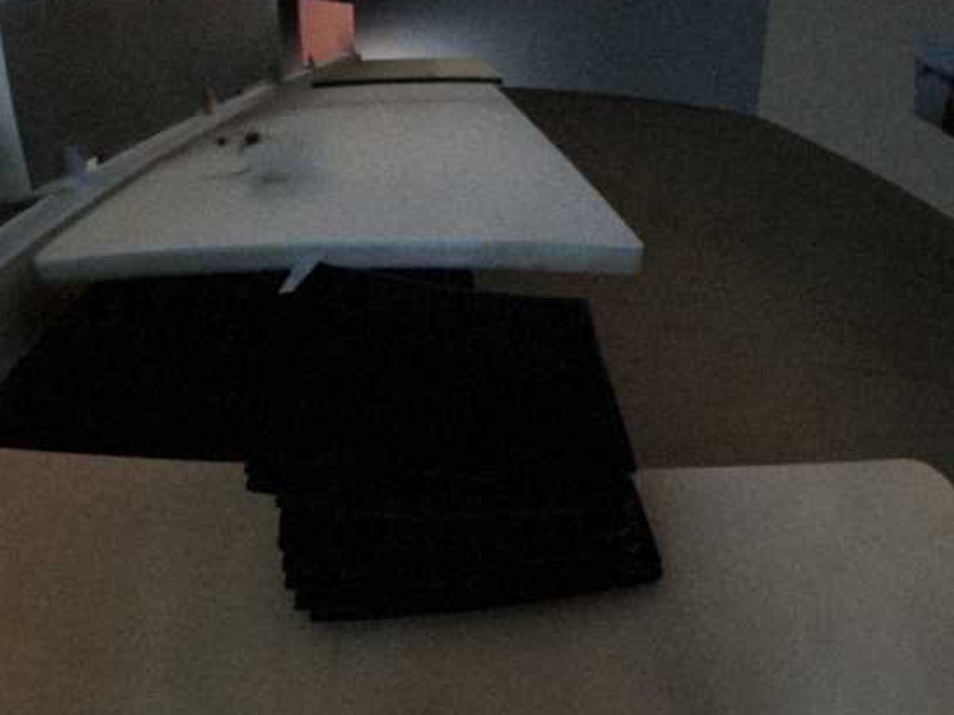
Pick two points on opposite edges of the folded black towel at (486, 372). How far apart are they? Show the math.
Physical span ≈ 14.4 cm
Endpoints: (275, 335), (615, 395)
Span in pixels = √((615 - 275)² + (395 - 335)²) = 345 px
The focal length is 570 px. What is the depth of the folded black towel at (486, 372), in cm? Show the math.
Depth = focal length × physical span / span in pixels = 570 × 14.4 / 345 = 23.8 cm
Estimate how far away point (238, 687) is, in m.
0.23
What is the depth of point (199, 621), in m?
0.25
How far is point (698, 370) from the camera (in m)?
1.70
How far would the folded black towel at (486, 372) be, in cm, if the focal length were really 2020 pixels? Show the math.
Depth = focal length × physical span / span in pixels = 2020 × 14.4 / 345 = 84.3 cm
